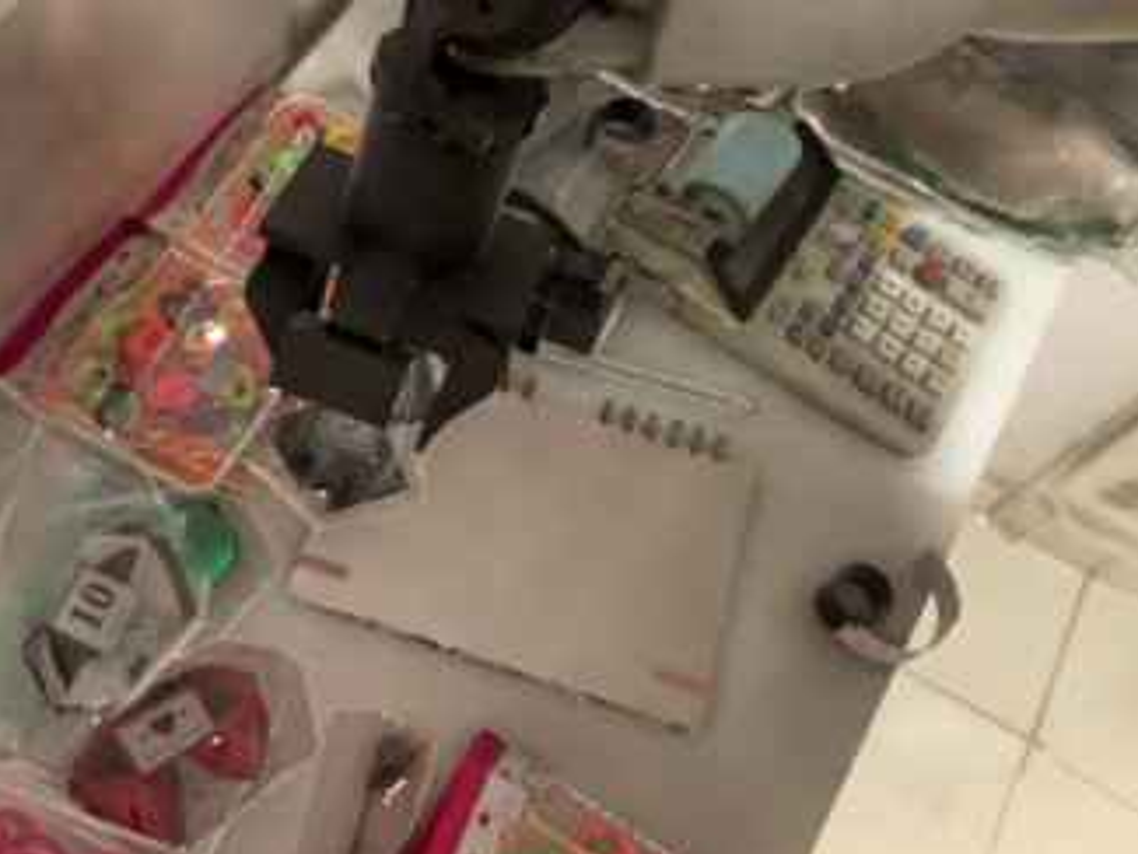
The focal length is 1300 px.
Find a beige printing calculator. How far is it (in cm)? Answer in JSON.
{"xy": [877, 362], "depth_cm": 69.6}
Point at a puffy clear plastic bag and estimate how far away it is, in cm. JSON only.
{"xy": [943, 131], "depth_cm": 70.9}
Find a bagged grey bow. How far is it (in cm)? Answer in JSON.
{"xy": [26, 698], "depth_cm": 52.7}
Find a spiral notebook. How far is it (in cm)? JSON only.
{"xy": [590, 565], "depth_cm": 63.9}
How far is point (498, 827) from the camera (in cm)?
53.0
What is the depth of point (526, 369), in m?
0.695
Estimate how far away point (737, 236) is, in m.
0.668
